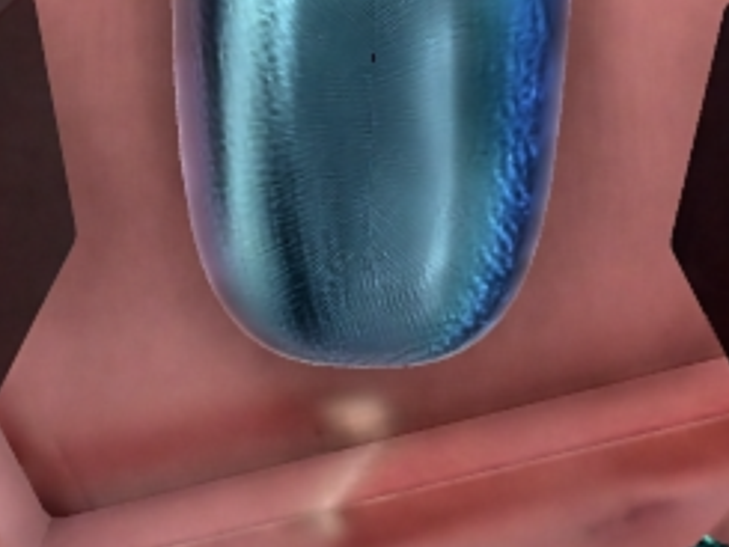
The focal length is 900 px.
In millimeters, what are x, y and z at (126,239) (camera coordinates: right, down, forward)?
(-28, -4, 107)

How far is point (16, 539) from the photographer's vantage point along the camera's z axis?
11.6 centimetres

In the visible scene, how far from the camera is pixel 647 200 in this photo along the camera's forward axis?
10.5cm

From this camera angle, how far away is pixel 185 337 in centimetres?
11.3

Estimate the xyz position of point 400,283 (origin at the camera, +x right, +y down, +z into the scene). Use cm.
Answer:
(0.4, 0.1, 8.7)

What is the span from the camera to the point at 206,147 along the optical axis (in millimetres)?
85

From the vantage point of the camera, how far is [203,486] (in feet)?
0.402

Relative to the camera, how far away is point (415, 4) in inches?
2.97

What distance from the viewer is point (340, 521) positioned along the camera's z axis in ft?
0.367

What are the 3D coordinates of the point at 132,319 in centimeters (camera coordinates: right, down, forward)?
(-2.9, 0.5, 11.2)

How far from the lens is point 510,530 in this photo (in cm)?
11.3

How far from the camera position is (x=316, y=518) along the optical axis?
0.112 metres
